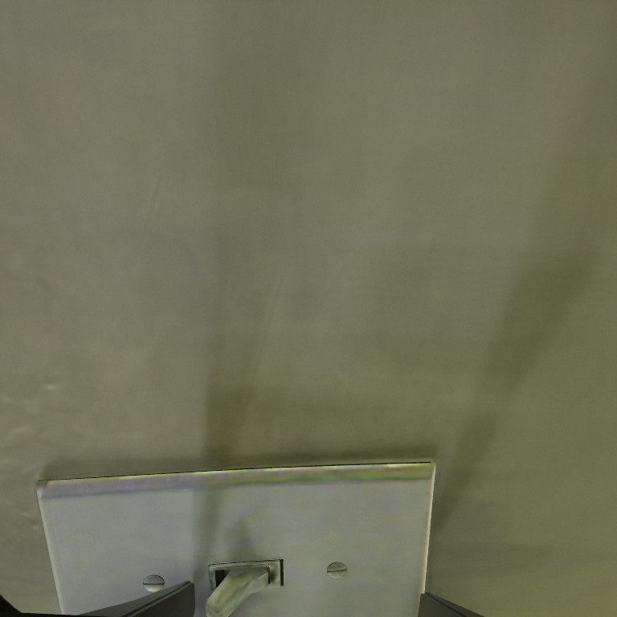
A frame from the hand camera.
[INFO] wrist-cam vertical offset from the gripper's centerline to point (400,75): 0.156 m up
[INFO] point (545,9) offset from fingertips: 0.059 m to the right, 0.172 m up, 0.017 m forward
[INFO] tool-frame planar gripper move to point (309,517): 0.001 m to the right, 0.027 m up
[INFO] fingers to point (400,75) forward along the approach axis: 0.014 m
